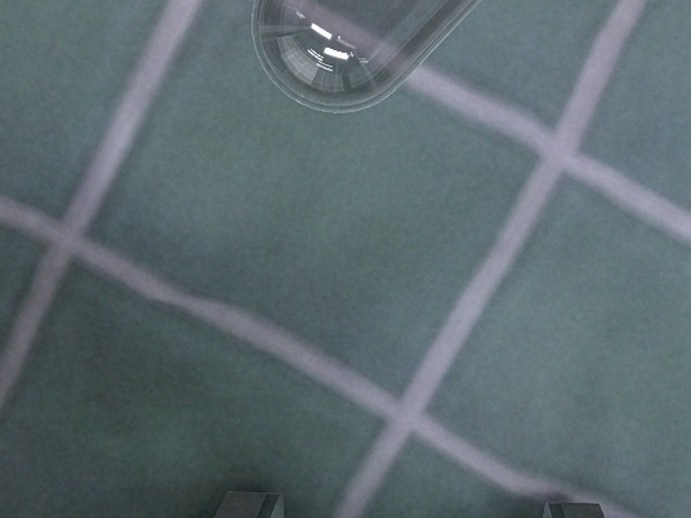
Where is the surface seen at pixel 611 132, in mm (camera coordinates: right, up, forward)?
(33, 16, 151)

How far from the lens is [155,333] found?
15.8cm

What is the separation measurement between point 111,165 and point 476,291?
0.157 feet

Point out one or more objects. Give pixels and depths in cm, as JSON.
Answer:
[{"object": "clear test tube", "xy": [333, 39], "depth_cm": 13.0}]

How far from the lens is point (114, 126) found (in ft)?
0.502

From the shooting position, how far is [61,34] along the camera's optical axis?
150 mm

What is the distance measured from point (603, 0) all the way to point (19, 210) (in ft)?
0.249

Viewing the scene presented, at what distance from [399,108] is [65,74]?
1.58 inches

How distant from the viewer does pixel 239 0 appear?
150 mm

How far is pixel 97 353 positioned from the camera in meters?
0.158

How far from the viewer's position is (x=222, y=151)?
15.3 cm

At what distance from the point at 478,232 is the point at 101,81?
49 millimetres

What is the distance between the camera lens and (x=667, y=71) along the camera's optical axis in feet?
0.490

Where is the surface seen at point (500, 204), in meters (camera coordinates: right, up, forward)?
(0.020, 0.007, 0.153)

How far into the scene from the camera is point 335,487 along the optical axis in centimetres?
16.1
